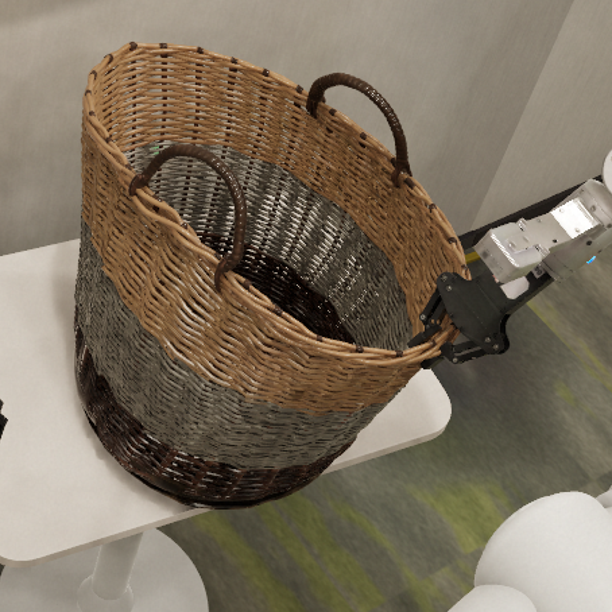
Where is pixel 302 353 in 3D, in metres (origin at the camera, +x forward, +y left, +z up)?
(1.461, 0.003, -0.044)

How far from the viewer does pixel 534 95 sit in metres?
2.643

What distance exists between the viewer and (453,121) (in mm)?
2535

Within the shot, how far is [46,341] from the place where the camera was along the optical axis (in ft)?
5.887

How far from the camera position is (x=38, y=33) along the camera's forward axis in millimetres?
1760

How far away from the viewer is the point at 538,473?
2.588 metres

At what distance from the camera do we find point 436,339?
4.913 feet

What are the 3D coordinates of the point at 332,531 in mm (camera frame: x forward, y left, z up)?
(2420, -39, -339)

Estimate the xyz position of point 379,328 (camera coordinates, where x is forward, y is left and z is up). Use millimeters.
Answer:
(1740, -80, -24)

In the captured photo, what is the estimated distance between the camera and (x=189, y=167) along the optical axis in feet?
5.862

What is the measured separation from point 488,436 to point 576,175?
2.085 ft

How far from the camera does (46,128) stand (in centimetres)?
189.4

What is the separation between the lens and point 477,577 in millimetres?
957
